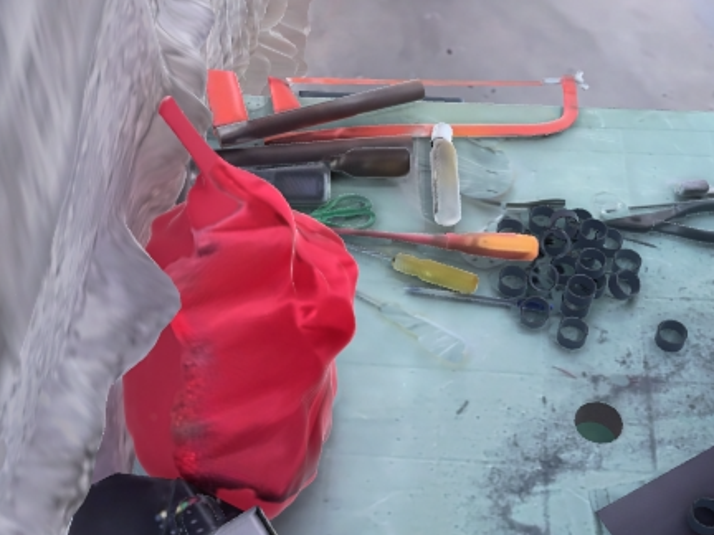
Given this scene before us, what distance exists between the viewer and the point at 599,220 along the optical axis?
126.3cm

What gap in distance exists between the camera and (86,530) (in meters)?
0.952

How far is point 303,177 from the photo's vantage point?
4.337 feet

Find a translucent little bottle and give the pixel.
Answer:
[450,210]

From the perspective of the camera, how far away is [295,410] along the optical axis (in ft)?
3.203

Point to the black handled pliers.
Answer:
(676, 213)

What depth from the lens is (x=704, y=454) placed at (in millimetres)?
1125

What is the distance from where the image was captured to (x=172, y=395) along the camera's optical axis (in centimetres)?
97.7

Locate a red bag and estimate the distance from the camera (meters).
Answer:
[227, 402], 0.963 meters

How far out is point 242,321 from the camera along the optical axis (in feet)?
3.102

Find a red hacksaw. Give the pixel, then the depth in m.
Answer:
(569, 108), 1.394 m

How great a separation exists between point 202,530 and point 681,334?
0.522 metres

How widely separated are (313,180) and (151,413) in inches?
16.02

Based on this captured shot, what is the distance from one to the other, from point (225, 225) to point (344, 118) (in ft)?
1.443

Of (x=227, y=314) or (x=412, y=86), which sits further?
(x=412, y=86)

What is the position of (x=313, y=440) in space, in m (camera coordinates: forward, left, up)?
(1.015, 0.036, -0.143)

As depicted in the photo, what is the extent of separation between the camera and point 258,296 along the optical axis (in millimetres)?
944

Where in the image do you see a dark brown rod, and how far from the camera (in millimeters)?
[392,98], 1359 millimeters

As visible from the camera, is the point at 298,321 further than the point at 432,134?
No

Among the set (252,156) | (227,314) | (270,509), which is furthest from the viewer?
(252,156)

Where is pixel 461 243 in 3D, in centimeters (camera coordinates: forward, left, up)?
(124.9, -10.7, 2.5)

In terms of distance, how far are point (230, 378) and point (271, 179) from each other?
16.09 inches
